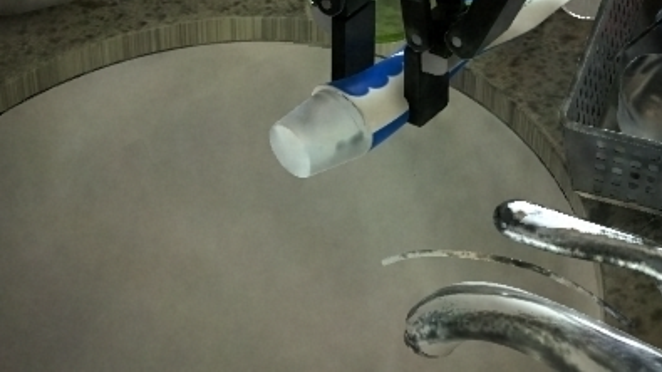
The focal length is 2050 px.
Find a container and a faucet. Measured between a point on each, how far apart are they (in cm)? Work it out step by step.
Container: pixel (644, 103), depth ≈ 95.9 cm
Faucet: pixel (448, 319), depth ≈ 80.2 cm
Offset across the image ≈ 12.7 cm
Depth offset = 95.9 - 80.2 = 15.7 cm
Total distance = sqrt(offset across the image^2 + depth offset^2) = sqrt(12.7^2 + 15.7^2) = 20.2 cm
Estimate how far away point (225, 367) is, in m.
1.038
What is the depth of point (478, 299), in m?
0.803
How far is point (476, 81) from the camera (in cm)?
101.5
